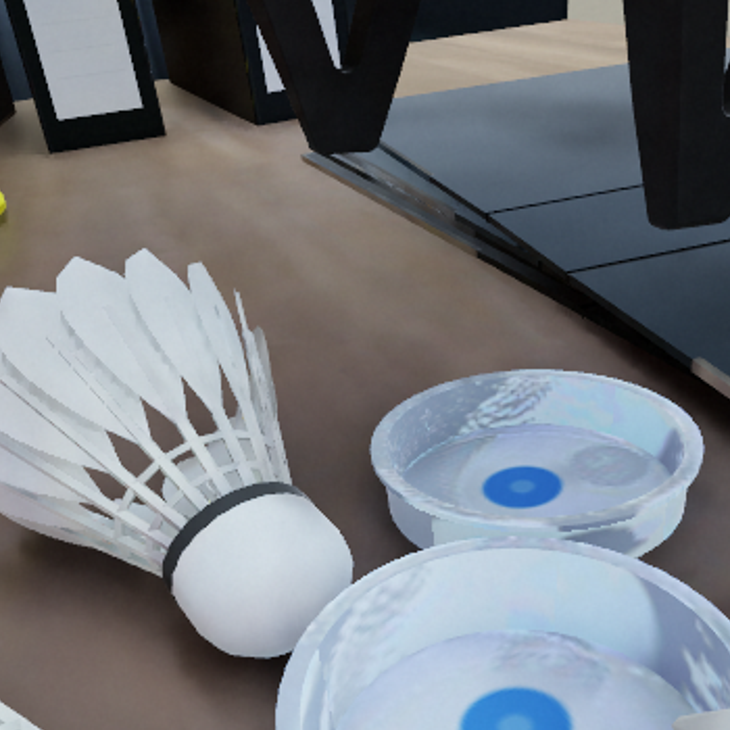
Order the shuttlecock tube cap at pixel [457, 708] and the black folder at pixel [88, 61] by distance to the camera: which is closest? the shuttlecock tube cap
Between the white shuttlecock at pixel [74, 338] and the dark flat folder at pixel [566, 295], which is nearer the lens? the white shuttlecock
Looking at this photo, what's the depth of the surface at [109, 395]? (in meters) 0.164 meters
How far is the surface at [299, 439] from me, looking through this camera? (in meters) 0.225 meters
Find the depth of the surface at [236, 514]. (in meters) 0.147 meters
